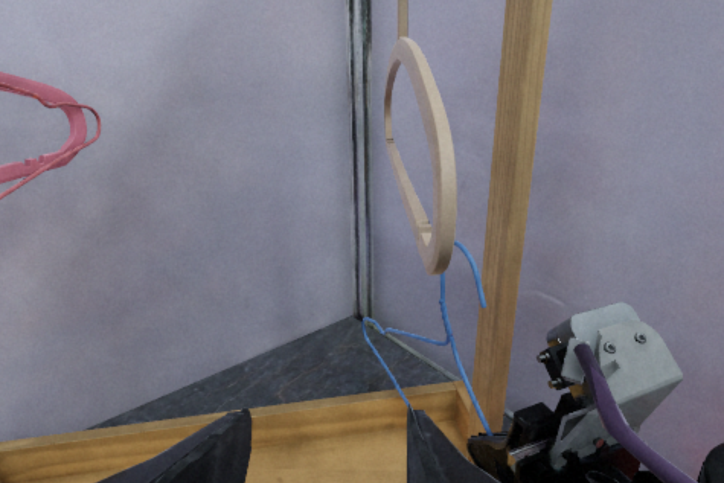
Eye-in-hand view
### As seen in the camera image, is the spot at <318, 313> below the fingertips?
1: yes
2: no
2: no

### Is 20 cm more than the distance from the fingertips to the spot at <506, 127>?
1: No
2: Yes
1: No

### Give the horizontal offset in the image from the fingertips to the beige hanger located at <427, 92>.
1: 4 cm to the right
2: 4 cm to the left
1: 4 cm to the right

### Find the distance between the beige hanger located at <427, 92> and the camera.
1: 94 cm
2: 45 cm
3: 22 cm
3: 22 cm

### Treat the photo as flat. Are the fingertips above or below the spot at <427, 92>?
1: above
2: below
2: below

